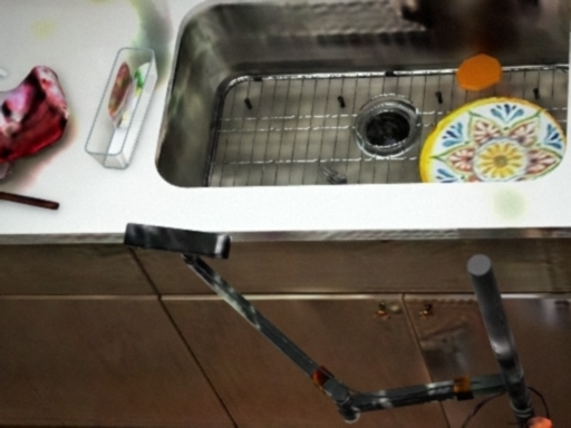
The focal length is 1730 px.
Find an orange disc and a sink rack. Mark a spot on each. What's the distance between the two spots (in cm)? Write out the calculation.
Orange disc: at (484, 65), depth ≈ 327.5 cm
Sink rack: at (341, 100), depth ≈ 333.8 cm
Difference in the image plane ≈ 27.5 cm
Depth difference = 333.8 - 327.5 = 6.3 cm
Total distance = sqrt(difference in the image plane^2 + depth difference^2) = sqrt(27.5^2 + 6.3^2) = 28.2 cm
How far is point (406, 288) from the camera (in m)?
3.098
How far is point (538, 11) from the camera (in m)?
3.172
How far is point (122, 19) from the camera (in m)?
3.276
